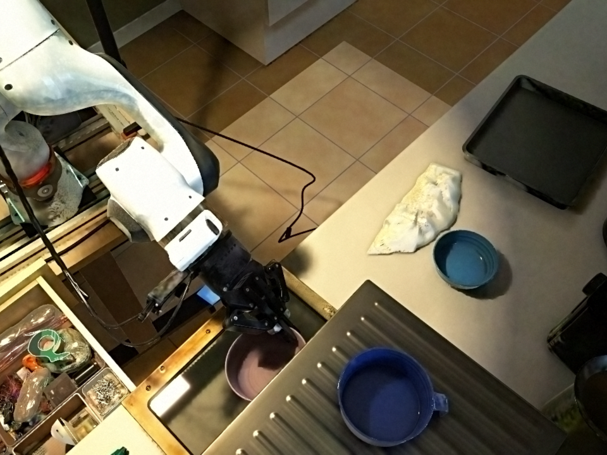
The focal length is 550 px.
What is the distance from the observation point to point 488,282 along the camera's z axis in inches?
41.10

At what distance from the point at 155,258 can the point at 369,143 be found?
1036 mm

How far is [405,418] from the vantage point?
66.0cm

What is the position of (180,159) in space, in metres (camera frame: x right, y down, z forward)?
(-0.180, -0.099, 0.800)

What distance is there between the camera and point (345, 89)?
259.4 cm

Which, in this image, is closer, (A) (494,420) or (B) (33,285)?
(A) (494,420)

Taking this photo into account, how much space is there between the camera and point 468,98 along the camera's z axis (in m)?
1.290

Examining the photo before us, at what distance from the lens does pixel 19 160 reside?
1050mm

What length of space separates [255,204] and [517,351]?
4.689 ft

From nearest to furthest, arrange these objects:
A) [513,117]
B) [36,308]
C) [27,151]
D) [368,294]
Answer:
[368,294]
[27,151]
[36,308]
[513,117]

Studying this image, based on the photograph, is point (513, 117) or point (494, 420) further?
point (513, 117)

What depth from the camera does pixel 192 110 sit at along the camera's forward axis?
8.272 feet

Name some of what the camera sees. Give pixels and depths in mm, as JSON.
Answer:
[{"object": "baking tray", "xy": [562, 161], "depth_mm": 1192}, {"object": "blue bowl", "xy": [374, 400], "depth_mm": 670}]

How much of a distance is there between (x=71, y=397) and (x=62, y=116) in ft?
2.188

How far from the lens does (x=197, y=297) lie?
1.906 m

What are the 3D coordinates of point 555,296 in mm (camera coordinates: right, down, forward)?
(458, 125, 1031)

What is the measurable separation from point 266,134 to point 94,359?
1.515 metres

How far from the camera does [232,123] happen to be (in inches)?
97.59
